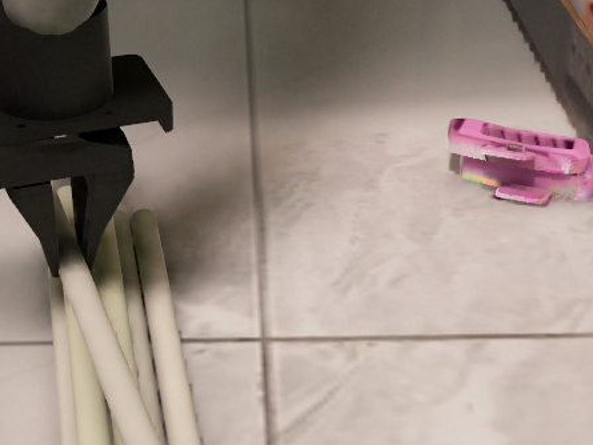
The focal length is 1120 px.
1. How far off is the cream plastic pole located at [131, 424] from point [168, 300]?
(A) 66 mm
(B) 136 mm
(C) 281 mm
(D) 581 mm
B
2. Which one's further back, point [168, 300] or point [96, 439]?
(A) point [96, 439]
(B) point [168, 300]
B
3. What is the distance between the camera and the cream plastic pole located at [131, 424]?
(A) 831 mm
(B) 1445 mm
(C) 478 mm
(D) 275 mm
C
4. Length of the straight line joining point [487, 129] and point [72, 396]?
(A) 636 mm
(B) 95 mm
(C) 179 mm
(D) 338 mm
D
